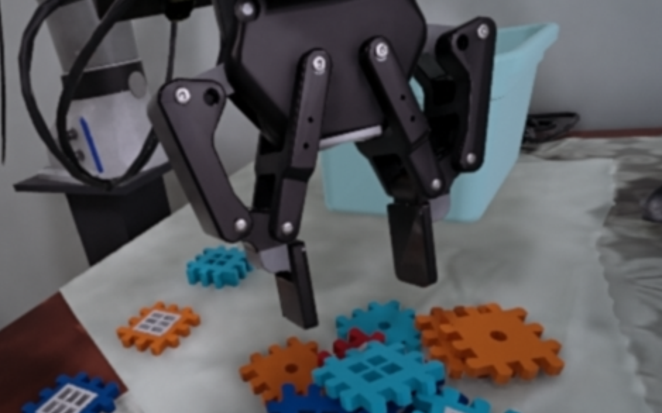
[request] Q: distance between the surface at 98,55 and the orange block at 487,344 (mm)?
[reply] Roughly 562 mm.
[request] please estimate depth for the surface at 374,319
In mm, please.
[reply] I'd say 277 mm.
[request] Is it the teal block at 371,379 or the surface at 137,361 that's farther from the camera?
[reply] The surface at 137,361 is more distant.
[request] Taking depth into account, what's the distance between the surface at 374,319 and the surface at 137,361 (mm)?
[reply] Around 148 mm, point to point.
[request] Work out whether the surface at 76,306 or the surface at 6,389 is the more distant one.
[reply] That would be the surface at 76,306.
[request] Please report the distance between the lens and the surface at 98,55. In mm, please.
[reply] About 562 mm.
[request] How far away from the viewer does the orange block at 487,344 sit (mm)?
[reply] I'd estimate 240 mm.
[request] the surface at 37,76 further from lens than the surface at 195,164
[reply] Yes.
